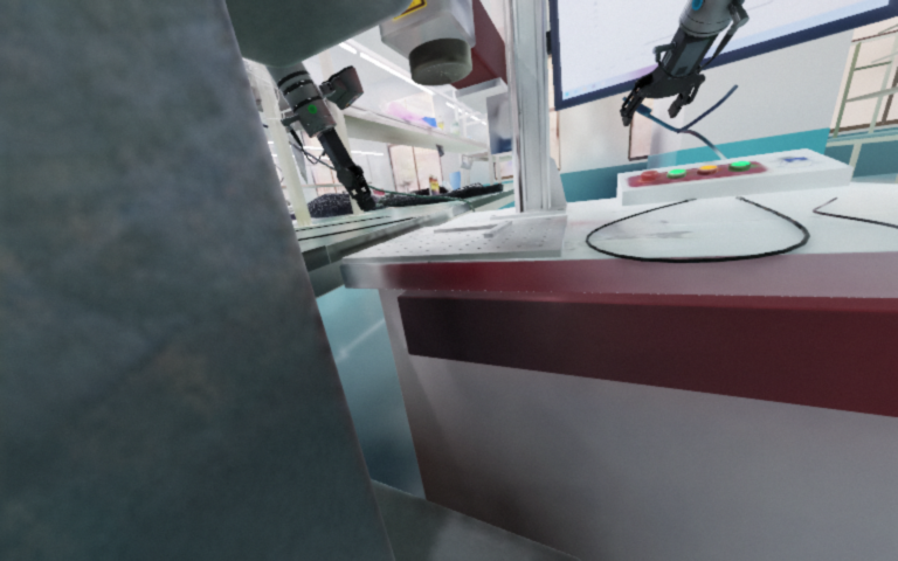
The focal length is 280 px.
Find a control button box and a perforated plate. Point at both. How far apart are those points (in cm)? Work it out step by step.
Control button box: at (810, 175), depth ≈ 48.2 cm
Perforated plate: at (511, 240), depth ≈ 38.3 cm
Gap in the image plane ≈ 54.7 cm
Depth gap = 48.2 - 38.3 = 9.9 cm
Straight-line distance = √(gap in the image plane² + depth gap²) = √(54.7² + 9.9²) = 55.6 cm
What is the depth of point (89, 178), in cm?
8.1
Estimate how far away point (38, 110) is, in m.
0.073
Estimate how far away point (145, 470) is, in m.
0.091
